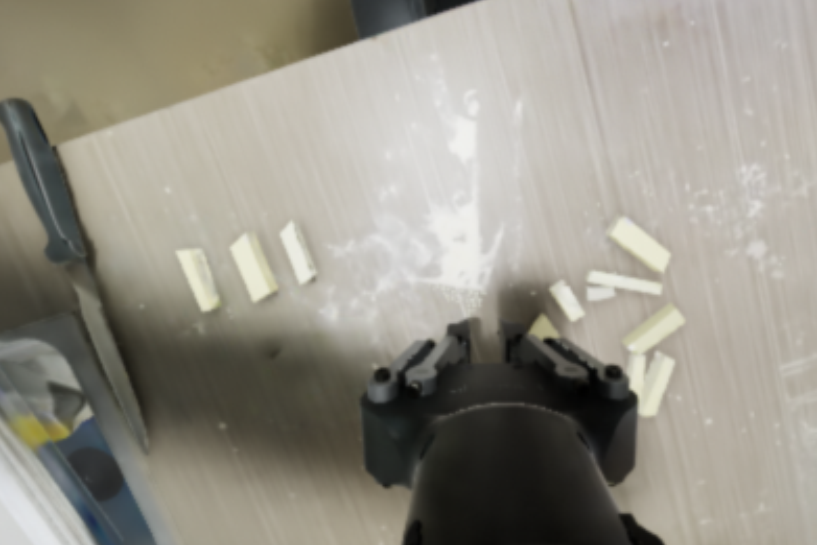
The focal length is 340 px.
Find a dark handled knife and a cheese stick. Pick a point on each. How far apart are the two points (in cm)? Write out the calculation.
Dark handled knife: pixel (38, 161), depth: about 24.0 cm
Cheese stick: pixel (657, 383), depth: about 26.2 cm
Offset in the image plane: about 47.7 cm
Depth offset = 26.2 - 24.0 = 2.2 cm
Straight-line distance = sqrt(offset in the image plane^2 + depth offset^2) = sqrt(47.7^2 + 2.2^2) = 47.8 cm
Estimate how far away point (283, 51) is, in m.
1.11
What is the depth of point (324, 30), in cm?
109.9
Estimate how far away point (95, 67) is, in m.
1.13
